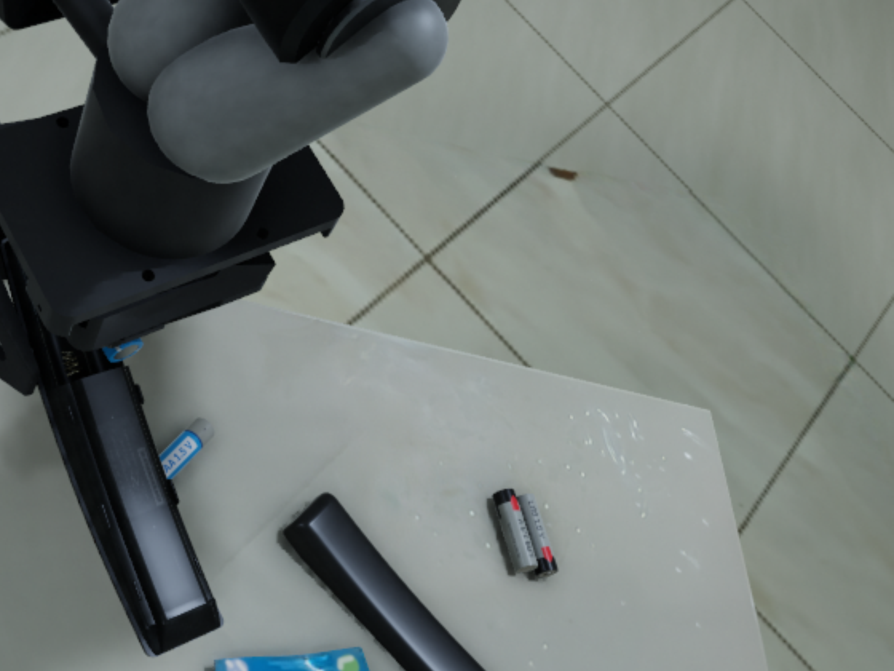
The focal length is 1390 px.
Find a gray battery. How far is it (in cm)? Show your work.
Pixel: (505, 508)
Opposite edges: (502, 490), (527, 571)
Size in pixels = sqrt((527 - 502)^2 + (571 - 490)^2) = 85 px
Physical size ≈ 5.0 cm
Distance from the camera = focal length * physical size / size in pixels = 1390 * 5.0 / 85 = 81.8 cm
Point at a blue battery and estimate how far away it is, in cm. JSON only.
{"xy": [184, 448], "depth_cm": 74.8}
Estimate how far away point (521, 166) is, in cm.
231.5
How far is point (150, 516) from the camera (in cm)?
51.1
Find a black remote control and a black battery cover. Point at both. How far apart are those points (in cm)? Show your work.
Black remote control: at (162, 548), depth ≈ 50.9 cm
Black battery cover: at (348, 575), depth ≈ 75.3 cm
Difference across the image ≈ 9.8 cm
Depth difference = 75.3 - 50.9 = 24.4 cm
Distance = sqrt(difference across the image^2 + depth difference^2) = sqrt(9.8^2 + 24.4^2) = 26.3 cm
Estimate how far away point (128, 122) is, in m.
0.38
